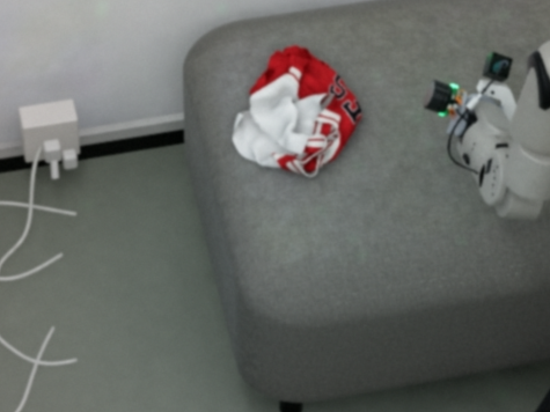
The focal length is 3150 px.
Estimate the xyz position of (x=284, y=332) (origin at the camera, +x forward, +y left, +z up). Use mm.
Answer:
(4441, -13, -179)

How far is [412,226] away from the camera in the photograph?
174.41 inches

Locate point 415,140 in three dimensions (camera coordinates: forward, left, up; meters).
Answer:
(4.502, -0.200, 0.094)

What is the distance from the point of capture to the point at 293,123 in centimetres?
448.5

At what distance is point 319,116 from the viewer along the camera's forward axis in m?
4.48

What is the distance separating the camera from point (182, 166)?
16.348ft

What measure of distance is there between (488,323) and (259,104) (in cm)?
45.3

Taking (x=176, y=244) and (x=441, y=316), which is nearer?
(x=441, y=316)

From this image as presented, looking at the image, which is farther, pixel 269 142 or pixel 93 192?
pixel 93 192

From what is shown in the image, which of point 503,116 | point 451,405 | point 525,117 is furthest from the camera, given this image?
point 451,405

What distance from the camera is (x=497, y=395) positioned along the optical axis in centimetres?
471.5

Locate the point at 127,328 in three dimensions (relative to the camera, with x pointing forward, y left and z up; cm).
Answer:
(478.9, 22.3, -18.6)

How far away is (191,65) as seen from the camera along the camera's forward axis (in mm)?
4663

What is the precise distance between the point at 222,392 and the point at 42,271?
360mm

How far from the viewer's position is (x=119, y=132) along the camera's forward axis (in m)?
4.94

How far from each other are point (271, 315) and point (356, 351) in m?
0.15

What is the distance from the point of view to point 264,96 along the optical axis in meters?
4.51

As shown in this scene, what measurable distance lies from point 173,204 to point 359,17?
47.4cm

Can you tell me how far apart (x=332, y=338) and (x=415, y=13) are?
0.54 metres

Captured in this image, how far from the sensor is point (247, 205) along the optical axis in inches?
175.68

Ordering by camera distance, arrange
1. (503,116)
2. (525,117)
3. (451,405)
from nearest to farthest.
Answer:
(525,117), (503,116), (451,405)

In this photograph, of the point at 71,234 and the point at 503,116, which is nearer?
the point at 503,116

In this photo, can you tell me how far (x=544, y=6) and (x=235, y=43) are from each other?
46.4 cm
